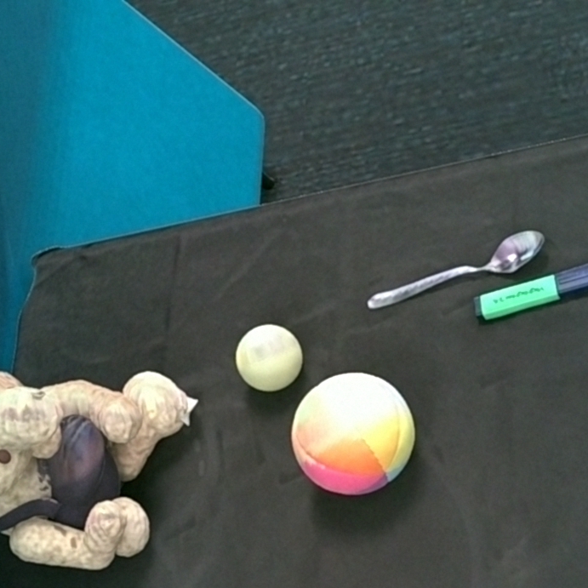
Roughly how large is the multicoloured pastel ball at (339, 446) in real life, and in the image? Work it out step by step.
Actual size ≈ 11.1 cm
Edge pixels: (309, 477), (396, 390)
Size in the image = √((396 − 309)² + (477 − 390)²) = 123 px
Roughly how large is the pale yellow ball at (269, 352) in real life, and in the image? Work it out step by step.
Actual size ≈ 6.3 cm
Edge pixels: (269, 325), (269, 390)
Size in the image = 390 − 325 = 65 px
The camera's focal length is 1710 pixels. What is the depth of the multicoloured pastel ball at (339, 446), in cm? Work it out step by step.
Depth = focal length × actual size / size in the image = 1710 × 11.1 / 123 = 154.3 cm
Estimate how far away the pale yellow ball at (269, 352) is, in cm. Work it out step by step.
Depth = focal length × actual size / size in the image = 1710 × 6.3 / 65 = 165.7 cm
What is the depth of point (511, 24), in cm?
252.9
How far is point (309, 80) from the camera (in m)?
2.63
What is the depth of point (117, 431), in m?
1.59
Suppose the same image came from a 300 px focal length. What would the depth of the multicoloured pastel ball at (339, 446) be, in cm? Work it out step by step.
Depth = focal length × actual size / size in the image = 300 × 11.1 / 123 = 27.1 cm
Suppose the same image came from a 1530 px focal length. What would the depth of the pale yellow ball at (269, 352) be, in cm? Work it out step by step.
Depth = focal length × actual size / size in the image = 1530 × 6.3 / 65 = 148.3 cm
